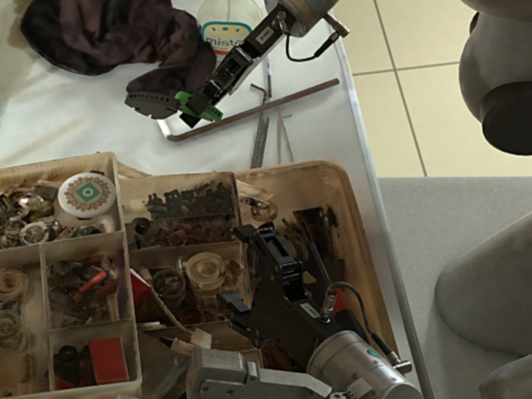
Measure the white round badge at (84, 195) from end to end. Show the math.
Actual span ~ 5.9 cm
Opposite edges: (57, 195), (115, 195)
Apparent span = 115 - 57 = 58 px
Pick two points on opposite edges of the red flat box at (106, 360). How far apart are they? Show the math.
Actual span ~ 3.0 cm
Opposite edges: (92, 363), (124, 357)
Apparent span = sqrt((124 - 92)**2 + (363 - 357)**2) = 33 px
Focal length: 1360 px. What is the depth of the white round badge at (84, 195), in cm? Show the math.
Depth = focal length * actual span / apparent span = 1360 * 5.9 / 58 = 138.3 cm
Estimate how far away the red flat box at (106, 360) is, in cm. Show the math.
Depth = focal length * actual span / apparent span = 1360 * 3.0 / 33 = 123.6 cm
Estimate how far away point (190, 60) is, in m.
1.734
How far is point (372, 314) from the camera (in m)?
1.425
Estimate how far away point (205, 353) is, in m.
1.083
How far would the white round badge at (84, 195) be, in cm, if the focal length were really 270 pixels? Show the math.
Depth = focal length * actual span / apparent span = 270 * 5.9 / 58 = 27.5 cm
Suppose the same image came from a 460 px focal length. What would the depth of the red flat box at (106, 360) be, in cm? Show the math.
Depth = focal length * actual span / apparent span = 460 * 3.0 / 33 = 41.8 cm
